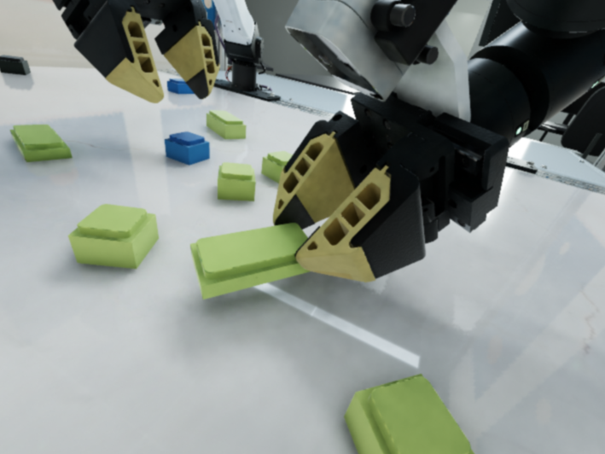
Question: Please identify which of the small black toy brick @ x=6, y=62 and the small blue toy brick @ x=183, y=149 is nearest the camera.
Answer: the small blue toy brick

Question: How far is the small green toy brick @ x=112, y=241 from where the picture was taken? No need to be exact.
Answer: 16 cm

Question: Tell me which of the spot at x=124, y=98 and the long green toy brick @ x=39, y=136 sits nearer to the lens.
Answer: the long green toy brick @ x=39, y=136

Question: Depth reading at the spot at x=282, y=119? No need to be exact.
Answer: 56 cm

